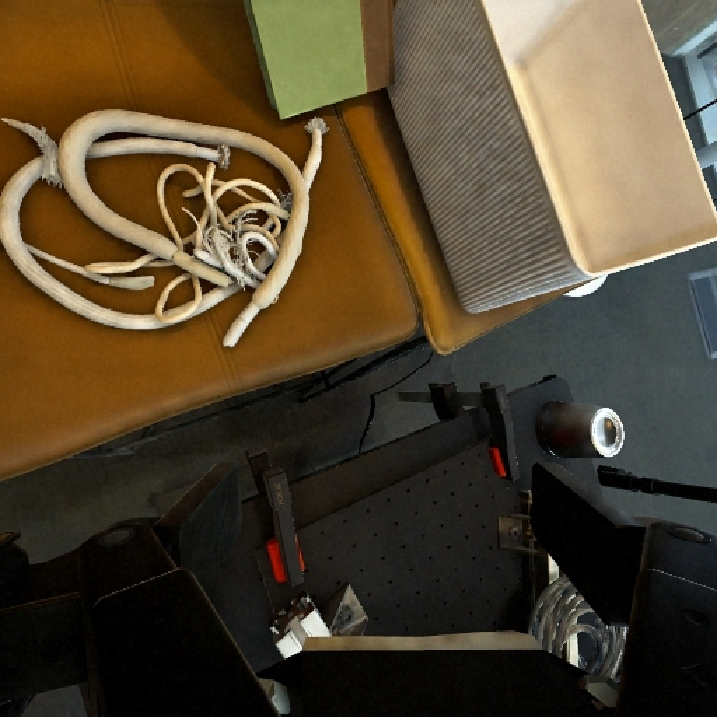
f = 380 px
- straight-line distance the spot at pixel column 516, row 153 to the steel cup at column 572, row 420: 30.4 cm.
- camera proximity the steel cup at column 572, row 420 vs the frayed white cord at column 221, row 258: The frayed white cord.
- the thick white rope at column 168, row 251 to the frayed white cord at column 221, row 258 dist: 5.2 cm.
